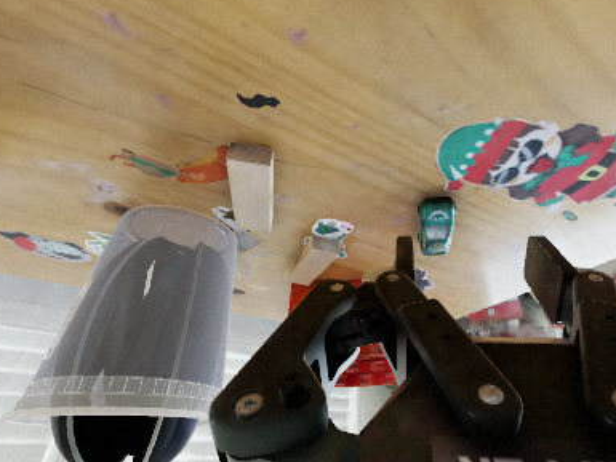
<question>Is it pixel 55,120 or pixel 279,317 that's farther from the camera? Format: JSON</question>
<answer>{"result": "pixel 279,317"}</answer>
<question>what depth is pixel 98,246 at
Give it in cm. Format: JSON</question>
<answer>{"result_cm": 36.1}</answer>
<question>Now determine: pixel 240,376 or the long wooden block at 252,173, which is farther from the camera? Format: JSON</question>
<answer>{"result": "long wooden block at 252,173"}</answer>
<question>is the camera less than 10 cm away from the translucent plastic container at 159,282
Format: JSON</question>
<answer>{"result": false}</answer>
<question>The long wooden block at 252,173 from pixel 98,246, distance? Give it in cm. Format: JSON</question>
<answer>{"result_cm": 20.1}</answer>
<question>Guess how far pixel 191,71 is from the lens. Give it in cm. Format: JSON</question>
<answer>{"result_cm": 19.1}</answer>
